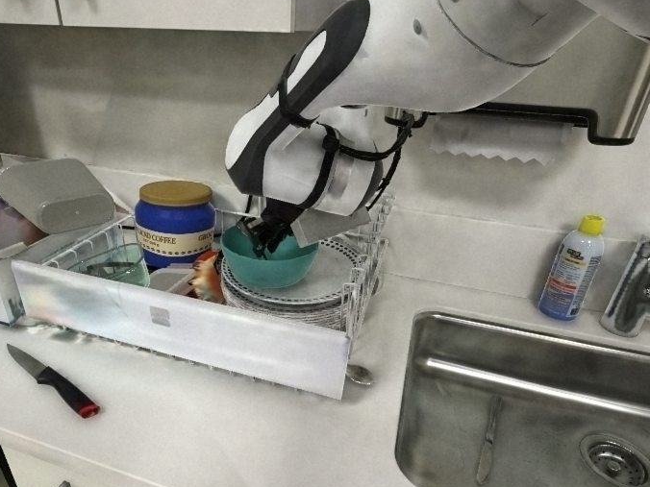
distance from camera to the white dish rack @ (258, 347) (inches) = 24.1
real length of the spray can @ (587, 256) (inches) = 6.7
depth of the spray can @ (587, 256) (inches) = 30.4
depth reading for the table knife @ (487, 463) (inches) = 28.2
